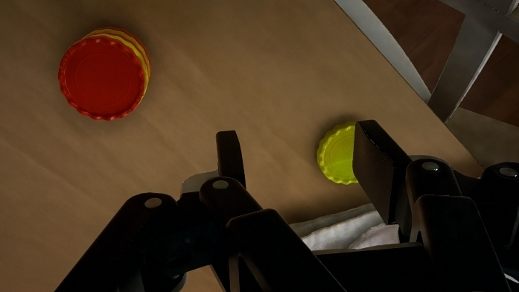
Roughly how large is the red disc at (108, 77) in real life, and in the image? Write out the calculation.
True span ≈ 3.2 cm
Endpoints: (58, 77), (145, 77)
Span in the image = 145 - 58 = 87 px
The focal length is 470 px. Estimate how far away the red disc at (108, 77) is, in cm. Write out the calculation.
Depth = focal length × true span / span in the image = 470 × 3.2 / 87 = 17.3 cm
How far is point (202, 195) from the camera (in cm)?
12.3
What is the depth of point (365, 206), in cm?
24.7
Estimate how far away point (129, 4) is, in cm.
19.2
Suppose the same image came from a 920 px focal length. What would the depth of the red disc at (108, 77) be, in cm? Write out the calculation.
Depth = focal length × true span / span in the image = 920 × 3.2 / 87 = 33.8 cm
